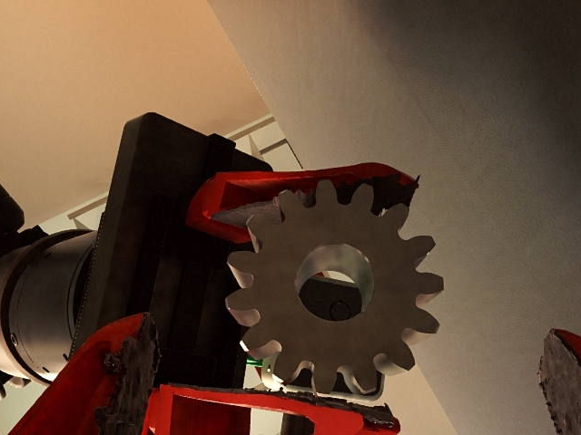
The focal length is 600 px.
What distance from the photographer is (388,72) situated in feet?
1.28

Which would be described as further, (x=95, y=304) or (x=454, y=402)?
(x=454, y=402)

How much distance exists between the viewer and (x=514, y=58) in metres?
0.25

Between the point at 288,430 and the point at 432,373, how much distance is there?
0.52m

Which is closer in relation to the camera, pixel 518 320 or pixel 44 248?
pixel 44 248

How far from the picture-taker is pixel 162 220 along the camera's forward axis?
17.6cm

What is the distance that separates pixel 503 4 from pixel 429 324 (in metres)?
0.18

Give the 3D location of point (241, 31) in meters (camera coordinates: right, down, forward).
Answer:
(-0.065, -0.244, 0.789)

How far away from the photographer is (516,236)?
0.33 metres

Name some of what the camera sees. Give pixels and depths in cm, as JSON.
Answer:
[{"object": "silver planetary gear", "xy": [278, 306], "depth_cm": 11.4}]

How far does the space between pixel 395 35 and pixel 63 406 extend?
0.32 metres

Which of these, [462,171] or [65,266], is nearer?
[65,266]

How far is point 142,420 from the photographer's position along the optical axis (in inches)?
3.39

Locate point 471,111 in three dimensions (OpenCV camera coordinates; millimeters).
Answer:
(94, -55, 309)

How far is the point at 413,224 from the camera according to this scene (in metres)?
0.49

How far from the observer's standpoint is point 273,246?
11.7 cm

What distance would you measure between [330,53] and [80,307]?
1.171 feet

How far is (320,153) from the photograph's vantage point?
2.282 ft
